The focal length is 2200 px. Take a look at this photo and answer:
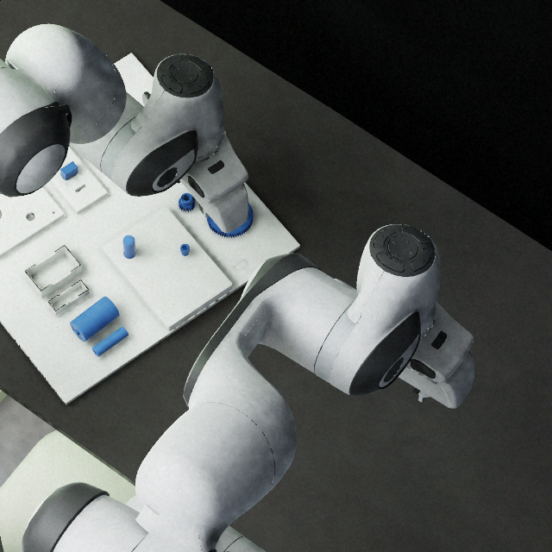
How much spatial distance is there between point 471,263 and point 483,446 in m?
0.27

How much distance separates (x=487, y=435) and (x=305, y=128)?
516 mm

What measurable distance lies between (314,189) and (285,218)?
6.1cm

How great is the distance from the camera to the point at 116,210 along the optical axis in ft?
9.73

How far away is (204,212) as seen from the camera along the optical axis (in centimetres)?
289.6

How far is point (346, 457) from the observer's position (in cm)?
281.6

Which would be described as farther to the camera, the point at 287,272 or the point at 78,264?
the point at 78,264

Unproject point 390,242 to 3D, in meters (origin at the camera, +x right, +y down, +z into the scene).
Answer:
(0.118, -0.034, 2.276)

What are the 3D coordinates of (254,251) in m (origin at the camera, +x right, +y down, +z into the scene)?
(-0.028, -0.033, 2.944)

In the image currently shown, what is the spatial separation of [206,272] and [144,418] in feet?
0.71

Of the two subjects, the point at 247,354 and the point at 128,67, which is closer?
the point at 247,354

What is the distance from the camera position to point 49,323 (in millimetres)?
2887

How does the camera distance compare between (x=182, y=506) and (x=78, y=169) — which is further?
(x=78, y=169)

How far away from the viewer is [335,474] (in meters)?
2.80

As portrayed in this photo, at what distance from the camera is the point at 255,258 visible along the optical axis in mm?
2939

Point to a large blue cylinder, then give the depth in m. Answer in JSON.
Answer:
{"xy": [108, 313], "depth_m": 2.863}

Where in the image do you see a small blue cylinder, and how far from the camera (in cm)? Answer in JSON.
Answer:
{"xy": [107, 342], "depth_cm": 285.9}

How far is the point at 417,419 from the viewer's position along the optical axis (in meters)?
2.84

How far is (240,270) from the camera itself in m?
2.93
